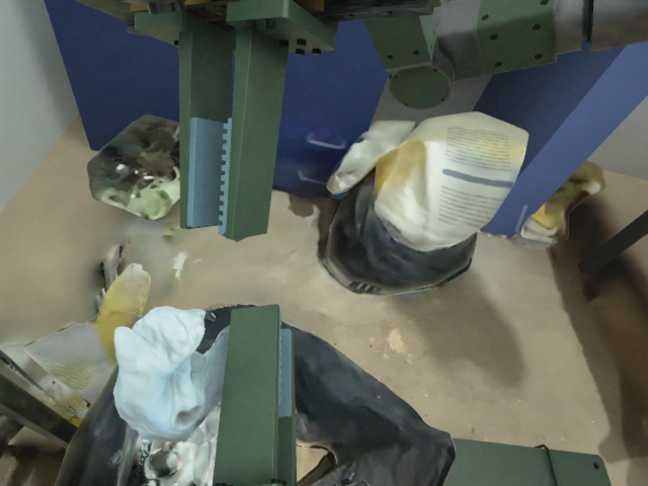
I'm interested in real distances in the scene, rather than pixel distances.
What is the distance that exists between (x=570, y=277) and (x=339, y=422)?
1296 mm

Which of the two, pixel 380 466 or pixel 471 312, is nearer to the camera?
pixel 380 466

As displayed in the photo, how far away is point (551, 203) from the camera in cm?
139.3

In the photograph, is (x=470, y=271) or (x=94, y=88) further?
(x=470, y=271)

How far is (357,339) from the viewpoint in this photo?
3.675 feet

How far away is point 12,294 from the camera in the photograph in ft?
3.265

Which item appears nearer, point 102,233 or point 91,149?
point 102,233

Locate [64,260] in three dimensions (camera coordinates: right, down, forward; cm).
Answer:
(-69.6, 4.7, 107.6)

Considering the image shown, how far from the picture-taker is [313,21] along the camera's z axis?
0.145 metres

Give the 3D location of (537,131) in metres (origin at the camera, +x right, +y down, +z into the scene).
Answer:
(0.651, -0.342, 1.228)

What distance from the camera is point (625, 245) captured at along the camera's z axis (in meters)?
1.330

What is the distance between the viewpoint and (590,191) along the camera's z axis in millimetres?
1407

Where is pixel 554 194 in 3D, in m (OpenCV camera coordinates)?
(0.793, -0.166, 1.383)

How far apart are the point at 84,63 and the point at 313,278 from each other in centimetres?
86.2

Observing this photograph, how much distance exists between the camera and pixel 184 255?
116.3 centimetres

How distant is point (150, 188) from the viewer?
887 millimetres

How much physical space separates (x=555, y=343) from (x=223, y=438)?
1.353m

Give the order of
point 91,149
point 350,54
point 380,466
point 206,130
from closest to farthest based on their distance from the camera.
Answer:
point 206,130 → point 380,466 → point 350,54 → point 91,149

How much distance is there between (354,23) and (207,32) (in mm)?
910

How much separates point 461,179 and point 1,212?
4.054 feet

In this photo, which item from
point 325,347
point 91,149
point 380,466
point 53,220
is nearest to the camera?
point 380,466

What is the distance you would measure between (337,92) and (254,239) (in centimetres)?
49.7

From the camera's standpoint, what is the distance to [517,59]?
1.233 ft
